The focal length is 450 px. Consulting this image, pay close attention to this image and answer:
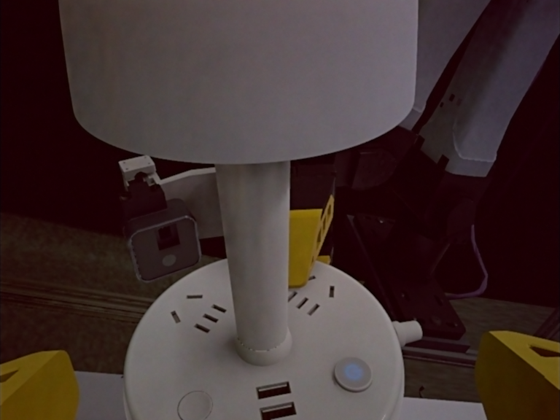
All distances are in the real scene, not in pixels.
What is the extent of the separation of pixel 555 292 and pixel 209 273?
6.174 feet

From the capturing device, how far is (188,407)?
166 mm

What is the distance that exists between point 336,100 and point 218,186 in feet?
0.203

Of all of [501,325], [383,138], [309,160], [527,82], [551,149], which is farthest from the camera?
[501,325]

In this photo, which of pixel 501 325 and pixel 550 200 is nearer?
pixel 550 200

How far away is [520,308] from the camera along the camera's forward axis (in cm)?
169.4

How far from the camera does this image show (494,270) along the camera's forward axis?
159.1 cm

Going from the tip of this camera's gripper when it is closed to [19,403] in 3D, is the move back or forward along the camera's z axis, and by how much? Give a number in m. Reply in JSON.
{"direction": "back", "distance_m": 0.020}

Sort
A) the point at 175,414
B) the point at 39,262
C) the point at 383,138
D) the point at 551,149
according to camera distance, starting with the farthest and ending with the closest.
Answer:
1. the point at 551,149
2. the point at 39,262
3. the point at 383,138
4. the point at 175,414

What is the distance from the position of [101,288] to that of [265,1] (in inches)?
46.78

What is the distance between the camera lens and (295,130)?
0.084 metres

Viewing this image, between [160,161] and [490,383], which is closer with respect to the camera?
[490,383]

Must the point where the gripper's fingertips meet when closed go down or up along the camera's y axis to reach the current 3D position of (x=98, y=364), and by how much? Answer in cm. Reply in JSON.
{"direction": "down", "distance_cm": 30.4}

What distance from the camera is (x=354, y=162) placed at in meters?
0.351

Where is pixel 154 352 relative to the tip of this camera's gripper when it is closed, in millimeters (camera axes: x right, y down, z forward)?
(-51, 29, 91)

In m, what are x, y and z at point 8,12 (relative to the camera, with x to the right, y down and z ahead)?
(-0.602, -0.439, 0.988)

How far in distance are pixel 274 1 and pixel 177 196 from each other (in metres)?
0.225

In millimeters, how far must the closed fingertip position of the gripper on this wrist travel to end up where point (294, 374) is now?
89

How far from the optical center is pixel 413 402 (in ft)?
1.192

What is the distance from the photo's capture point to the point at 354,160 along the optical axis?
0.349 m

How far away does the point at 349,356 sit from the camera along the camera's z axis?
7.06 inches

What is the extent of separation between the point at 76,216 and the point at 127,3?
1.334 metres

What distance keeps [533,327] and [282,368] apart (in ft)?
5.725

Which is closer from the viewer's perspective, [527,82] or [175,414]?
[175,414]

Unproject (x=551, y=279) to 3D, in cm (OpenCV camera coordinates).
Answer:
(101.8, 26.1, 167.1)

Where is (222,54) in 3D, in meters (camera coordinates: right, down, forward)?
(-0.010, -0.027, 0.076)

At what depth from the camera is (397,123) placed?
100 mm
